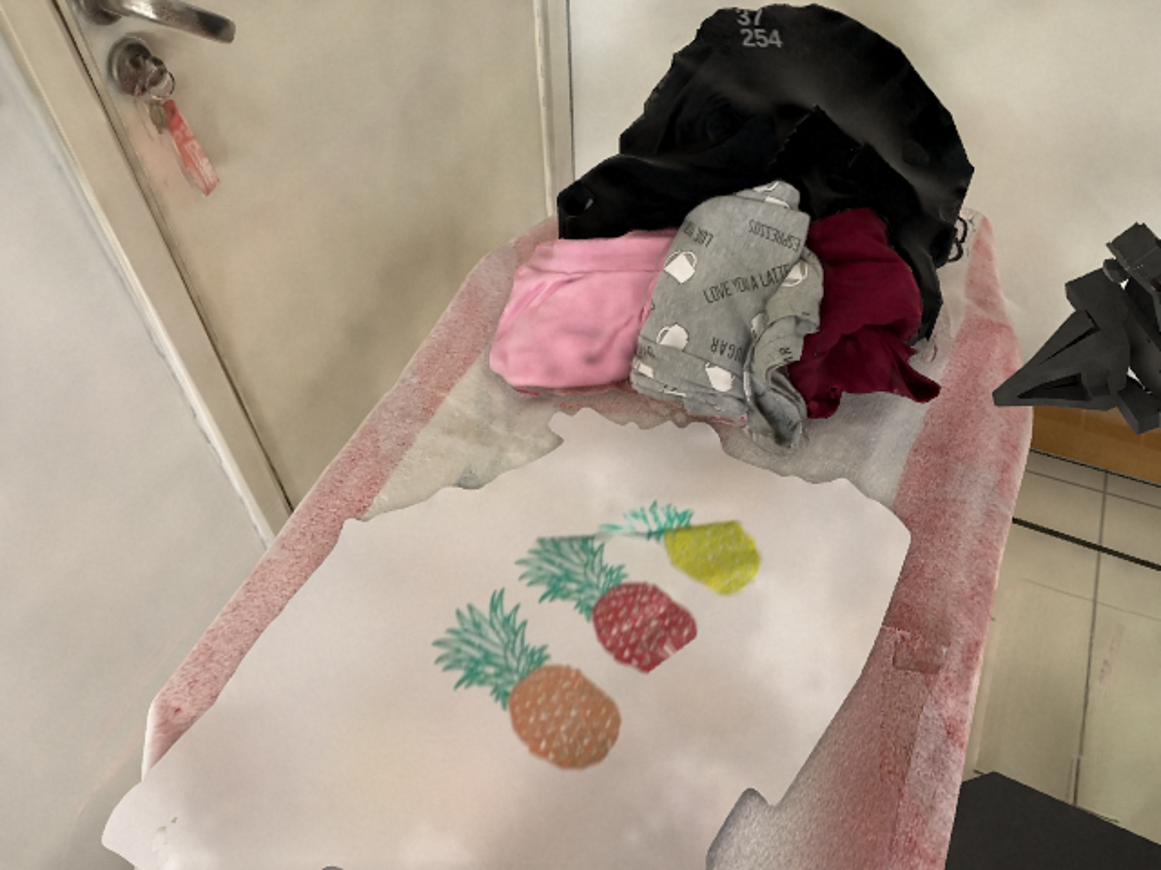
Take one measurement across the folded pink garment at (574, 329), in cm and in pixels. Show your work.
Actual size ≈ 16.2 cm
Endpoints: (560, 395), (595, 237)
Apparent size = √((595 - 560)² + (395 - 237)²) = 162 px
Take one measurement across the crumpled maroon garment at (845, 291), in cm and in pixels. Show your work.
Actual size ≈ 17.4 cm
Endpoints: (829, 216), (867, 392)
Apparent size = √((867 - 829)² + (392 - 216)²) = 180 px
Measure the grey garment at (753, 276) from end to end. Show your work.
Actual size ≈ 22.7 cm
Endpoints: (710, 416), (783, 181)
Apparent size = √((783 - 710)² + (416 - 181)²) = 246 px
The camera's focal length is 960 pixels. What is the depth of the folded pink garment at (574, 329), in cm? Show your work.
Distance = focal length × actual size / apparent size = 960 × 16.2 / 162 = 96.0 cm
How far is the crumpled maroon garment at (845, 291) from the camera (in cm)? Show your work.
Distance = focal length × actual size / apparent size = 960 × 17.4 / 180 = 92.8 cm
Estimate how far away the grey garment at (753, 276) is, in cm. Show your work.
Distance = focal length × actual size / apparent size = 960 × 22.7 / 246 = 88.6 cm
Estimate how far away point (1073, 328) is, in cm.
64.7
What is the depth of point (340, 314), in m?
1.26
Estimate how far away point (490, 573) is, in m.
0.85
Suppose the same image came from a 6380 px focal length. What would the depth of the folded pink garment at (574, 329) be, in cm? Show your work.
Distance = focal length × actual size / apparent size = 6380 × 16.2 / 162 = 638.0 cm
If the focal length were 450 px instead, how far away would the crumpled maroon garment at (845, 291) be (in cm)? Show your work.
Distance = focal length × actual size / apparent size = 450 × 17.4 / 180 = 43.5 cm
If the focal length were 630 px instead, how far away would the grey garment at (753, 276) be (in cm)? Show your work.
Distance = focal length × actual size / apparent size = 630 × 22.7 / 246 = 58.1 cm
